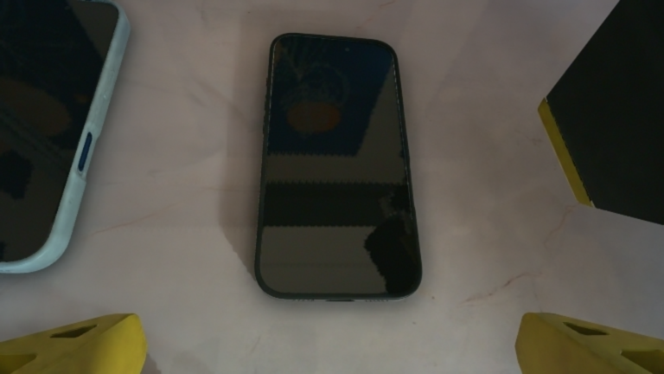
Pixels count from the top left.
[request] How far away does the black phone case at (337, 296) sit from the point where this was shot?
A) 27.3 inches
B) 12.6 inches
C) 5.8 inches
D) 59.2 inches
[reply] C
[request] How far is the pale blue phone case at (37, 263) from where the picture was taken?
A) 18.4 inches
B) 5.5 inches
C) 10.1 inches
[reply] B
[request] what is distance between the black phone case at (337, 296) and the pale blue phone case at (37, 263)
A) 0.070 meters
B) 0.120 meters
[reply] B
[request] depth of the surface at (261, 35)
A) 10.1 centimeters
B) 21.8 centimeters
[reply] B
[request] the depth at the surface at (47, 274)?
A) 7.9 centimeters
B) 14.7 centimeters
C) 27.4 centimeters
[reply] B
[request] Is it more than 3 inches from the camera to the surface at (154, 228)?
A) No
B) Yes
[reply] B
